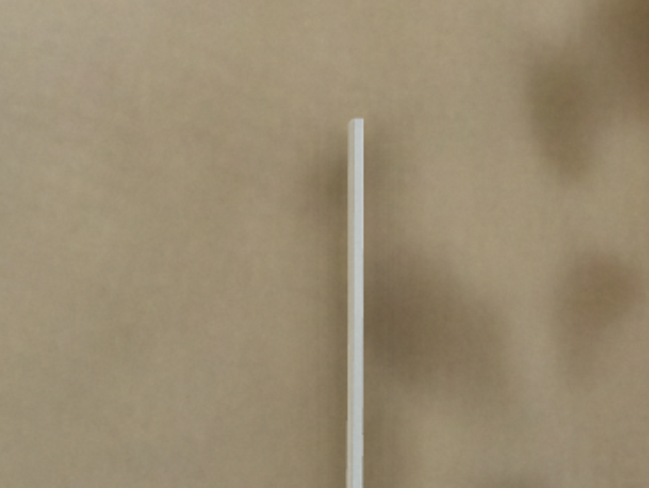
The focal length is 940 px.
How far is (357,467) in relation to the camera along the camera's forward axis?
0.359 ft

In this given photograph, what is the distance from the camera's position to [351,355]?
0.110 m

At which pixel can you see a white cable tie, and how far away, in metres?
[355,133], 0.110 metres

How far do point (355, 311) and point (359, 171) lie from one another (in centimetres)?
1.6

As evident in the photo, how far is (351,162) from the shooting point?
0.111m

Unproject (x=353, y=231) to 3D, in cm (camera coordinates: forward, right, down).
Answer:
(11.0, 0.3, -0.1)

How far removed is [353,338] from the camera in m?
0.110

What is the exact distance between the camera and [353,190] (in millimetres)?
110

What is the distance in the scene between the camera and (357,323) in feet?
0.360

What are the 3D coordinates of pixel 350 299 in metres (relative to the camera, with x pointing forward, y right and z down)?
(0.112, 0.003, 0.007)

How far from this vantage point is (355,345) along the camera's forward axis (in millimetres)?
110

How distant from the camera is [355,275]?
11.0cm
